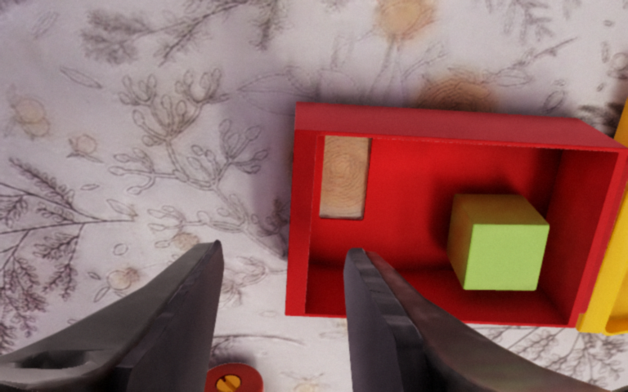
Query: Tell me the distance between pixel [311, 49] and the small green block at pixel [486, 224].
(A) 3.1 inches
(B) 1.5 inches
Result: A
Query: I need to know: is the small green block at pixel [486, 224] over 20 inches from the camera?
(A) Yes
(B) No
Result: B
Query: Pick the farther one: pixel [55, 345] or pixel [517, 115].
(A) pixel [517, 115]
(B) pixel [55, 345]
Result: A
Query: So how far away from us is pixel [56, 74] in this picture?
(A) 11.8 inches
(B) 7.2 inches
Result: B
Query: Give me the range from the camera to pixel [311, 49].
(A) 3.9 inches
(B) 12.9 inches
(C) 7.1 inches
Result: C
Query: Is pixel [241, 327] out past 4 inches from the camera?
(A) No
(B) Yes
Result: B
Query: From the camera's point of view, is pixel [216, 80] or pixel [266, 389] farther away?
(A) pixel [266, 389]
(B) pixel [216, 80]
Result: A
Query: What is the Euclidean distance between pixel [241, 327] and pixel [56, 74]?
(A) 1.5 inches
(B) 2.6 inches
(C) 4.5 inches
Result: C
